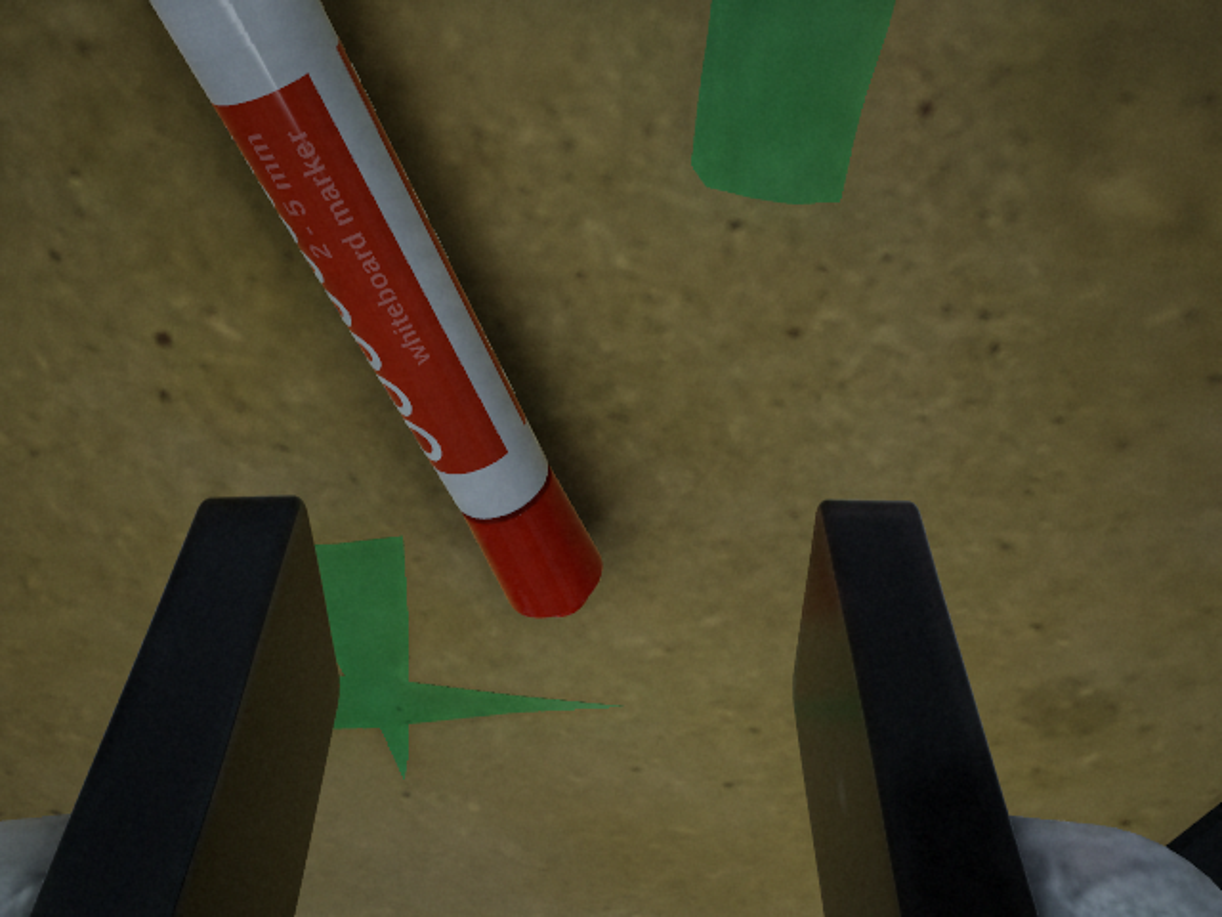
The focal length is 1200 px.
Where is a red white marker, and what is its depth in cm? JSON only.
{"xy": [275, 111], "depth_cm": 14.5}
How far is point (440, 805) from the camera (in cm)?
28.0
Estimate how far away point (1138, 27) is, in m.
0.152
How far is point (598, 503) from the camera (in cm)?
21.2
